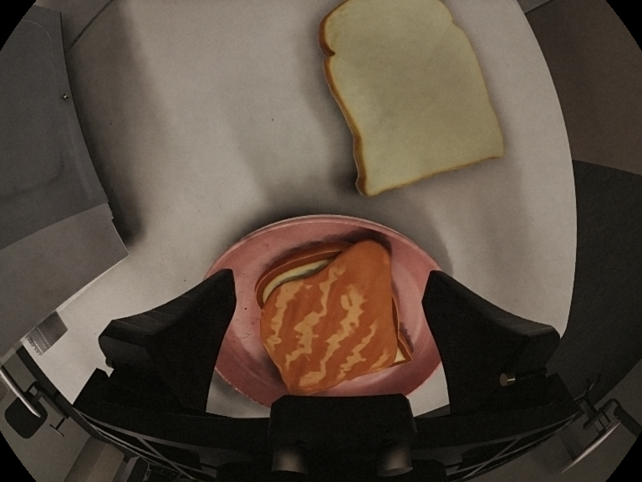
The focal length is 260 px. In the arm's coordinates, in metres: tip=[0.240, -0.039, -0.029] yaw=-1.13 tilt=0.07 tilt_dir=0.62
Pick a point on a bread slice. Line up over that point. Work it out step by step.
Bread slice: pixel (374, 67)
Going straight down, the gripper lands at: (329, 251)
Gap right in the image ≈ 0.024 m
Gap up in the image ≈ 0.119 m
Image right, in the arm's axes = (cos(yaw), sin(yaw)) = (cos(-1.13), sin(-1.13)) = (0.427, -0.904)
Image up, in the arm's axes = (-sin(yaw), cos(yaw)) = (0.904, 0.427)
Move = gap right × image right + gap up × image up = 0.024 × (0.427, -0.904) + 0.119 × (0.904, 0.427) = (0.118, 0.029) m
Goal = tip + move = (0.240, -0.039) + (0.118, 0.029) = (0.358, -0.010) m
Distance to move = √(0.118² + 0.029²) = 0.122 m
Lined up already (within 0.02 m)? 0.122 ≥ 0.02, so no
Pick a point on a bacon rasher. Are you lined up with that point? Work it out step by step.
Bacon rasher: pixel (330, 345)
Going straight down, the gripper lands at: (329, 251)
Gap right in the image ≈ 0.004 m
Gap up in the image ≈ -0.079 m
Image right, in the arm's axes = (cos(yaw), sin(yaw)) = (cos(-1.13), sin(-1.13)) = (0.427, -0.904)
Image up, in the arm's axes = (-sin(yaw), cos(yaw)) = (0.904, 0.427)
Move = gap right × image right + gap up × image up = 0.004 × (0.427, -0.904) + (-0.079) × (0.904, 0.427) = (-0.070, -0.037) m
Goal = tip + move = (0.240, -0.039) + (-0.070, -0.037) = (0.170, -0.076) m
Distance to move = √((-0.070)² + (-0.037)²) = 0.079 m
Lined up (within 0.02 m)? 0.079 ≥ 0.02, so no
